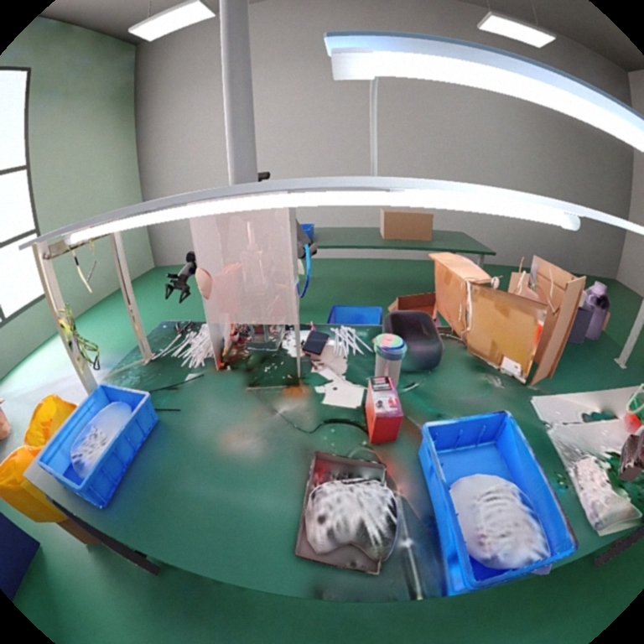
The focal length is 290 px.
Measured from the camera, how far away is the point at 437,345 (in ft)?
2.924

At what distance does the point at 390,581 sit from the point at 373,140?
2.502 feet

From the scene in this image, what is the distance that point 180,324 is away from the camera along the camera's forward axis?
1312 mm

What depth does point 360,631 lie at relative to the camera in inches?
25.16

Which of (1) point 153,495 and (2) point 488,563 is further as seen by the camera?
(1) point 153,495

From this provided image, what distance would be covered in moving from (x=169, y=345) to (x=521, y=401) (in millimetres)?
1372

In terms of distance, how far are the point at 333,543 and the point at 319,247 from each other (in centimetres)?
240.1

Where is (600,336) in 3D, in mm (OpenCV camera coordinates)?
(1471, 77, 1012)

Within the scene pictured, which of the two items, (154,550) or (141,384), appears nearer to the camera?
(154,550)

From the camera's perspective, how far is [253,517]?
512 mm

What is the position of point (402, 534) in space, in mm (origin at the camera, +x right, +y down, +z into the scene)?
(164, 436, 463)

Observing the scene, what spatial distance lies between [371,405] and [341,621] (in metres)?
0.959

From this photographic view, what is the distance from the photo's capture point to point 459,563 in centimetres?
33.9

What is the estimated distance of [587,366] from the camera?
2.746 ft

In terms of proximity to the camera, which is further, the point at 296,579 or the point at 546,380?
the point at 546,380

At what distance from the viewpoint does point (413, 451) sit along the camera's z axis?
655 millimetres

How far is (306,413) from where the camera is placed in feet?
2.617
